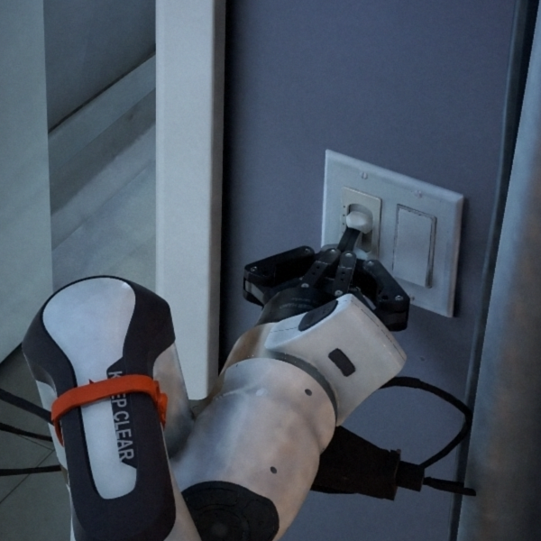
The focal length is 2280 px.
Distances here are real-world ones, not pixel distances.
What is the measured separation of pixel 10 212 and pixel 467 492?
5.693ft

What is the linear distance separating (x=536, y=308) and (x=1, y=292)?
6.189 ft

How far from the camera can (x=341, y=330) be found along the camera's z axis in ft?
5.058

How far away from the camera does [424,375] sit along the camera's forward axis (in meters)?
1.800

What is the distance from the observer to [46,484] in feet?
10.517

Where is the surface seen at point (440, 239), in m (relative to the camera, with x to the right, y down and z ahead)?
(0.127, -0.023, 1.710)

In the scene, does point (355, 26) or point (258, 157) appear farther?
point (258, 157)

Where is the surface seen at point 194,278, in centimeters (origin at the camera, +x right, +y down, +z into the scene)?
(-6.2, 0.6, 185.8)

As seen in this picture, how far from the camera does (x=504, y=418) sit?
1.589m

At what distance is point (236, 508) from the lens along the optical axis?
145.4cm

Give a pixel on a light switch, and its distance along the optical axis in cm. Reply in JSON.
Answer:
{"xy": [408, 253], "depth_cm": 173.1}

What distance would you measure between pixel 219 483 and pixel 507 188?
0.297 m

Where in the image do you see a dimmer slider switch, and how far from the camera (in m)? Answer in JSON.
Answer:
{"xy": [353, 222], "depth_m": 1.735}

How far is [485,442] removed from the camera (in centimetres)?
160.7

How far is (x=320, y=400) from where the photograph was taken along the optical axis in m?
1.540

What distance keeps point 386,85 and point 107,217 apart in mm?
2046

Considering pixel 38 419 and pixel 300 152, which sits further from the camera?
pixel 38 419

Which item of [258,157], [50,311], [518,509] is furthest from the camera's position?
[258,157]

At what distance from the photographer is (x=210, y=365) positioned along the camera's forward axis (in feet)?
6.240
